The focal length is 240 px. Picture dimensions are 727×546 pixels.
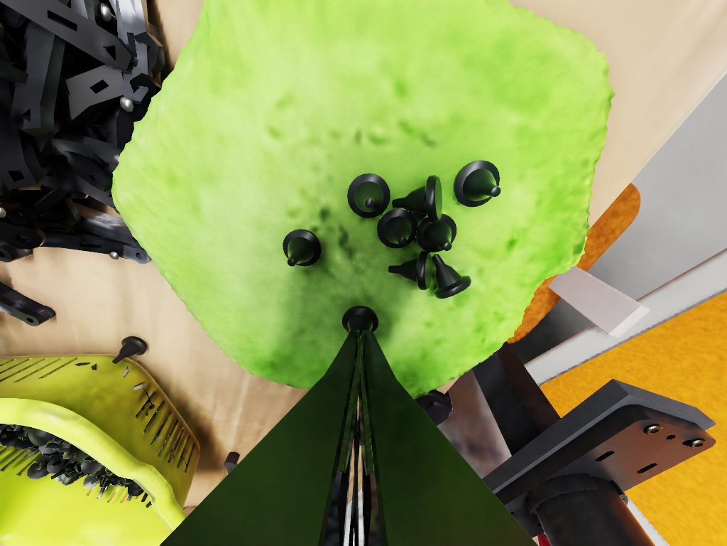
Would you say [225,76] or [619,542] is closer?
[225,76]

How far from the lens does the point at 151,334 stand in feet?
0.54

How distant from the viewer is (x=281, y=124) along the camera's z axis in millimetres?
80

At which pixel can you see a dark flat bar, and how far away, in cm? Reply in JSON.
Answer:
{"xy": [33, 308], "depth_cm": 15.1}

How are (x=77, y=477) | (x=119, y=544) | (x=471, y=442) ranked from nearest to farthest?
(x=119, y=544)
(x=77, y=477)
(x=471, y=442)

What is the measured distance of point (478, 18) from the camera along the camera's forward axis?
2.66 inches

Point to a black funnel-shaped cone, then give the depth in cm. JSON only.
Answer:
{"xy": [365, 198], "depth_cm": 7.7}

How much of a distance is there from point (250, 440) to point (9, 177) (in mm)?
237

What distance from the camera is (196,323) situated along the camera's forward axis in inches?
6.31

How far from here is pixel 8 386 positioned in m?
0.14

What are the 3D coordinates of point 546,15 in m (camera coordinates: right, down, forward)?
(0.067, -0.094, 0.089)

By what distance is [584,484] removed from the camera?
177mm

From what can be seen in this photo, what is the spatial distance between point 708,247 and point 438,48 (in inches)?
54.85

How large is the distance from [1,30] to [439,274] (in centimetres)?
15.3

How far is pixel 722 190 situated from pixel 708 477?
97.7 centimetres

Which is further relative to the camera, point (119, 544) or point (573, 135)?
point (119, 544)

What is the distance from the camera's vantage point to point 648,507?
1.024ft

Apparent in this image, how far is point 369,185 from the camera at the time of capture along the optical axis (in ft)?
0.27

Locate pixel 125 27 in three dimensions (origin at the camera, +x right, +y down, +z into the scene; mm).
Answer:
(-81, -83, 82)

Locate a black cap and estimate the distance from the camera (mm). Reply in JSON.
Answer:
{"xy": [363, 313], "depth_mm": 100}
